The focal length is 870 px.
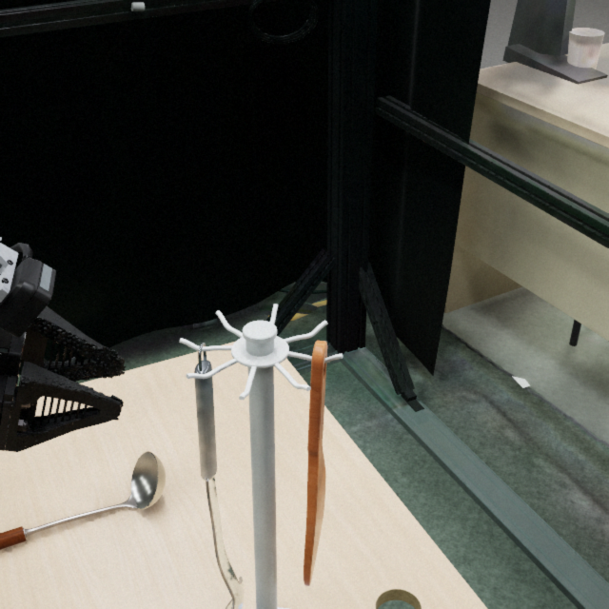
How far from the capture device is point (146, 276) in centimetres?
238.4

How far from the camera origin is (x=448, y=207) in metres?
1.952

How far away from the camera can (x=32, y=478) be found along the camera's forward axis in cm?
110.9

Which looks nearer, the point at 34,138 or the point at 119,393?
the point at 119,393

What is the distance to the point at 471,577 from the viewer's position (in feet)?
5.689

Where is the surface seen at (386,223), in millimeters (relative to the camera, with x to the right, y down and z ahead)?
(214, -211, 2252)

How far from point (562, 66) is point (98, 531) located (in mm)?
1721

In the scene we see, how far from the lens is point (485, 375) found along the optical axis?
230.3 centimetres

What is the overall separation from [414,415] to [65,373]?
154.5 centimetres

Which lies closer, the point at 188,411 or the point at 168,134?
the point at 188,411

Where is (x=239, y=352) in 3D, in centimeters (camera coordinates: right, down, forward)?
(-4.6, 3.4, 61.7)

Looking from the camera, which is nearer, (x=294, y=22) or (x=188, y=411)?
(x=188, y=411)

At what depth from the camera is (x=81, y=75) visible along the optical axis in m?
2.044

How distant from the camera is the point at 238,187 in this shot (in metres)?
2.325

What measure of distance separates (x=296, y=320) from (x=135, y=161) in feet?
2.190

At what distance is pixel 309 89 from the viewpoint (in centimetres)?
232.5

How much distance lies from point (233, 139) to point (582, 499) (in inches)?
47.89
